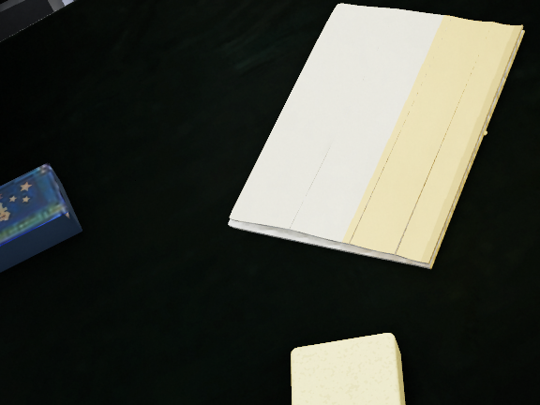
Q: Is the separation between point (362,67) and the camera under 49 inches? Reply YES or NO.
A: YES.
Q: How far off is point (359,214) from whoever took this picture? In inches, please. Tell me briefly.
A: Around 33.8 inches.
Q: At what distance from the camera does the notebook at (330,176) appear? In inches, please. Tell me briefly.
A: Roughly 34.8 inches from the viewpoint.
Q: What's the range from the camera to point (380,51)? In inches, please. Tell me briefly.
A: I'd estimate 37.1 inches.
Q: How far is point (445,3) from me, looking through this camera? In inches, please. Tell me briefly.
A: Roughly 37.8 inches from the viewpoint.
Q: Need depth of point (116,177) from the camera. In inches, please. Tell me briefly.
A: Close to 37.2 inches.
